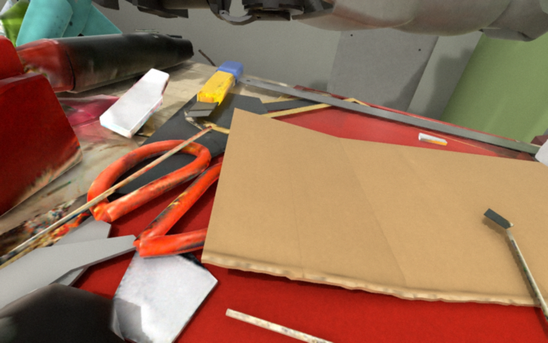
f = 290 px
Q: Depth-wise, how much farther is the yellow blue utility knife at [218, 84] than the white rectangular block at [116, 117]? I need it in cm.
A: 8.2
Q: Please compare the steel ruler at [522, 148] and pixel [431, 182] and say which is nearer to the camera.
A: pixel [431, 182]
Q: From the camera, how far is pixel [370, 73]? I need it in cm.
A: 61.3
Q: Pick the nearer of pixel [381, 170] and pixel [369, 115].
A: pixel [381, 170]
